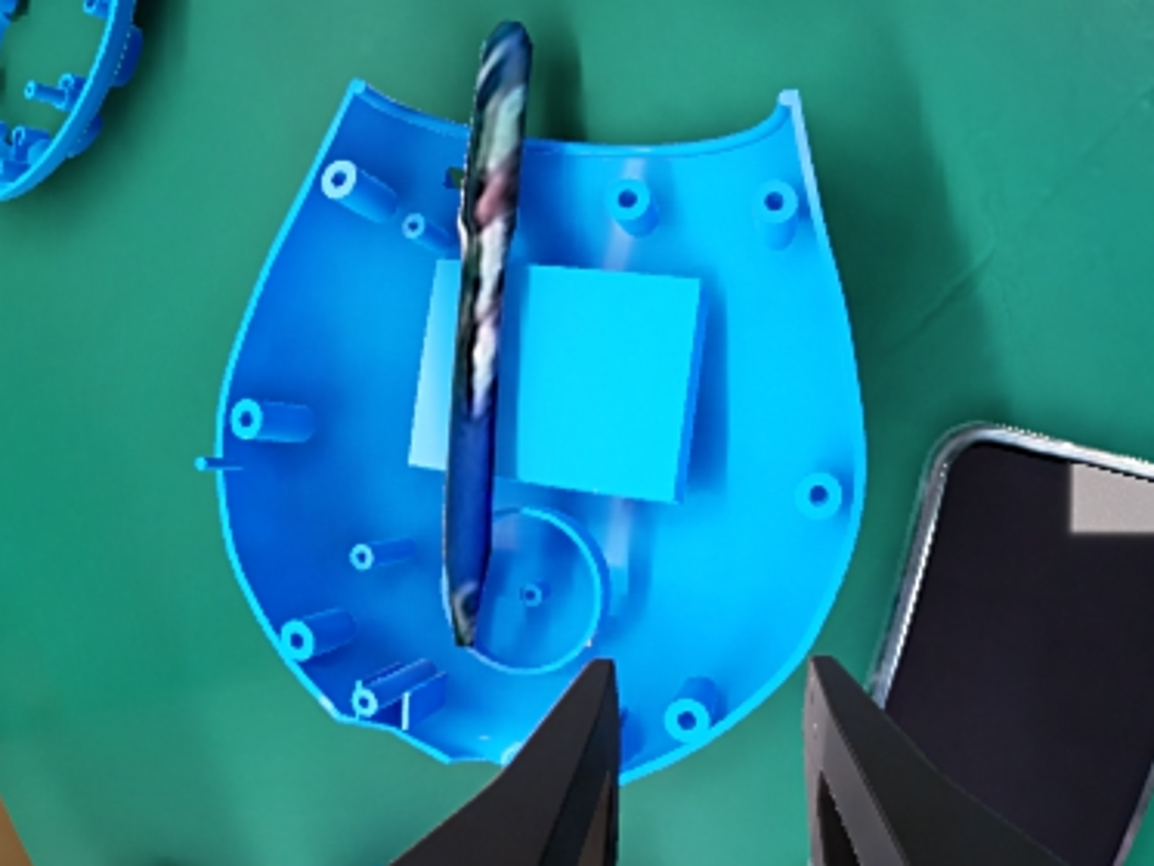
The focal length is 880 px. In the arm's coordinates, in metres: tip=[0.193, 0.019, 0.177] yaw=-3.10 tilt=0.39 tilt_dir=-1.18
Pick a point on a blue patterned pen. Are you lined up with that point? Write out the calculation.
Blue patterned pen: at (487, 252)
Going straight down, the gripper lands at: (758, 547)
Error right in the picture ≈ -0.057 m
Error up in the picture ≈ 0.065 m
Picture right, in the arm's axes = (cos(yaw), sin(yaw)) = (cos(-3.10), sin(-3.10)) = (-0.999, -0.042)
Picture up, in the arm's axes = (-sin(yaw), cos(yaw)) = (0.042, -0.999)
Move = error right * picture right + error up * picture up = -0.057 * (-0.999, -0.042) + 0.065 * (0.042, -0.999) = (0.060, -0.063) m
Target = tip + move = (0.193, 0.019) + (0.060, -0.063) = (0.253, -0.044) m
Length of the move = sqrt(0.060^2 + (-0.063)^2) = 0.087 m
Lined up (within 0.02 m)? 0.087 >= 0.02, so no
